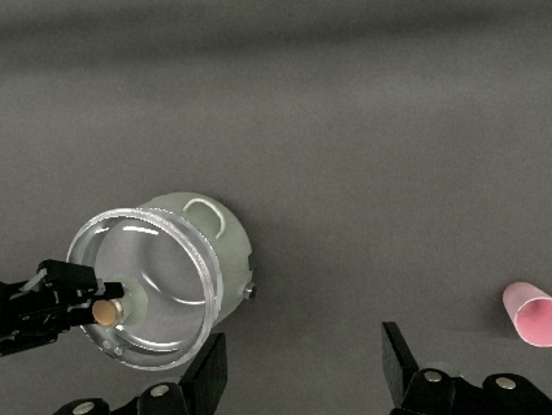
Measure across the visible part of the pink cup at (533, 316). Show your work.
Actual size ≈ 7.7 cm
Endpoints: (520, 337), (547, 294)
Size in pixels = √((547 − 520)² + (337 − 294)²) = 51 px
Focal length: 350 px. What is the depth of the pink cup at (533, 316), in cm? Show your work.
Distance = focal length × actual size / size in pixels = 350 × 7.7 / 51 = 52.8 cm
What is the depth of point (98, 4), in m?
0.669
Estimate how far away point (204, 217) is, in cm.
57.5
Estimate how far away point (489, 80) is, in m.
0.573
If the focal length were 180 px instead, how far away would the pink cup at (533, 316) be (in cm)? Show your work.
Distance = focal length × actual size / size in pixels = 180 × 7.7 / 51 = 27.2 cm
